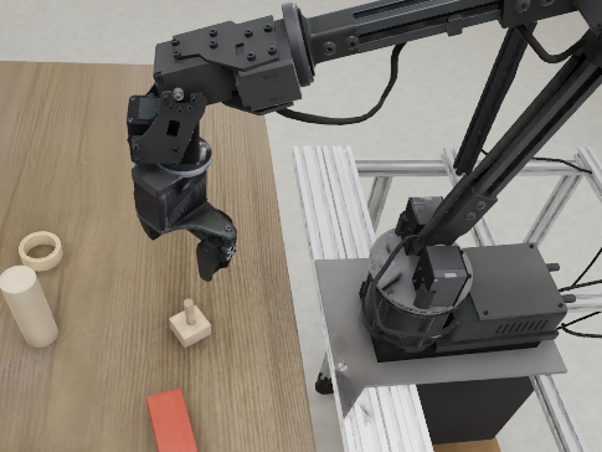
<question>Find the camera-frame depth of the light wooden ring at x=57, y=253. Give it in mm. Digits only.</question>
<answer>647</answer>
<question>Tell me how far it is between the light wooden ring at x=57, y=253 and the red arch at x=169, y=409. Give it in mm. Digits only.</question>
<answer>223</answer>
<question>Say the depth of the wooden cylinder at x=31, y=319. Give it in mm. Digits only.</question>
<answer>553</answer>
